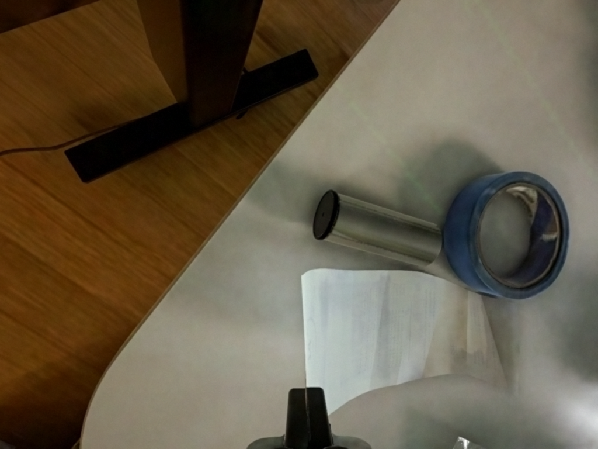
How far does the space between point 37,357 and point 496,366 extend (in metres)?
0.954

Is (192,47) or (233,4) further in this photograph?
(192,47)

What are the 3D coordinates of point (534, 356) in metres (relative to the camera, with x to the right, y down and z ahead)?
(0.202, 0.113, 0.294)

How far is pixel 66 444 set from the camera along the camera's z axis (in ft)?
2.685

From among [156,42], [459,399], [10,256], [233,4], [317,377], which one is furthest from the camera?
[10,256]

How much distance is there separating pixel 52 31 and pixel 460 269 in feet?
3.321

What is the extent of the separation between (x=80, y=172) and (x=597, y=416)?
888 millimetres

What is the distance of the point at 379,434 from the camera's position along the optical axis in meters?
0.256

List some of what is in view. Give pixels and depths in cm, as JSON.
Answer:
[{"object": "blue tape ring", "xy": [463, 238], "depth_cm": 24.7}, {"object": "white paper strip", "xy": [396, 329], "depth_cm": 23.5}, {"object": "silver cylindrical container", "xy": [374, 237], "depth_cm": 21.7}]

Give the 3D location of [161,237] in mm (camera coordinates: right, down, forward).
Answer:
(-352, 32, 875)

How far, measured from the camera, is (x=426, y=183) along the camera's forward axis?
263 mm

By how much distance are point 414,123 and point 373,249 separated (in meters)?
0.107

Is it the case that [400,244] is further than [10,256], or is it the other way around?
[10,256]

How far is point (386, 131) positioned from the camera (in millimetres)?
254

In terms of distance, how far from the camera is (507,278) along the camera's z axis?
0.910 ft

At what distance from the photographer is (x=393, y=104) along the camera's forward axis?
25.5cm

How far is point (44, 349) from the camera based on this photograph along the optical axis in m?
0.803

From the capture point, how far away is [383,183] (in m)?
0.254
